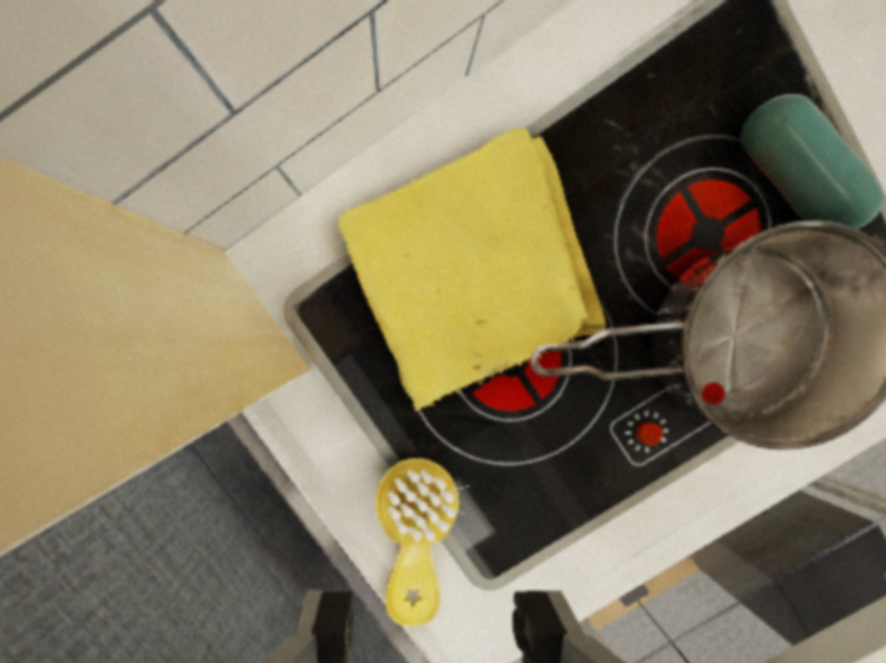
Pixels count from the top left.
Is the yellow folded cloth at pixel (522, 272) at a distance of less than 10 in from the tips of the gripper fingers?
Yes.
In this picture, the silver pan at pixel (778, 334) is left of the gripper or right?
Right.
How would you describe where pixel (821, 450) is, relative to the fingers, on all three gripper axes (inches)?
Right by 8.6 in; up by 0.7 in; forward by 3.1 in.
What would it take, sideways and vertically, for the arm to point at pixel (837, 384) (inches)?
Right by 7.7 in; up by 2.3 in.
Is pixel (453, 374) right of the gripper or left of it?
Right.
I need the approach-axis distance from the fingertips to the yellow brush. Measure in inches.
Roughly 2.2 in.
